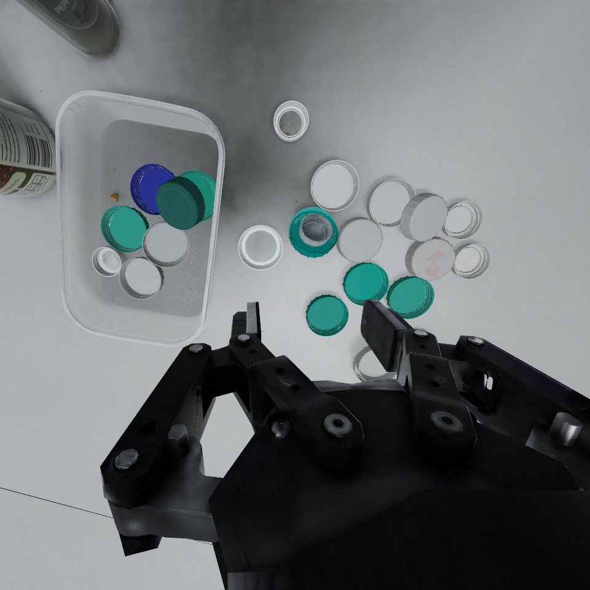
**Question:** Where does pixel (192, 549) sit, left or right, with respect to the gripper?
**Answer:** left

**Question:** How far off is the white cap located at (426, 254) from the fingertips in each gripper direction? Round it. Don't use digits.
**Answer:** twelve centimetres to the right; one centimetre up; ten centimetres forward

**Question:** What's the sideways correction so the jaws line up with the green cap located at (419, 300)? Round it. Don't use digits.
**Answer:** thirteen centimetres to the right

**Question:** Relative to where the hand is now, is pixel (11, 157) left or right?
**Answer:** left

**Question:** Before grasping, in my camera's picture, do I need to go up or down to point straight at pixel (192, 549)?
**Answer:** down

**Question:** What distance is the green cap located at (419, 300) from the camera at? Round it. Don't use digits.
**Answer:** twenty-nine centimetres

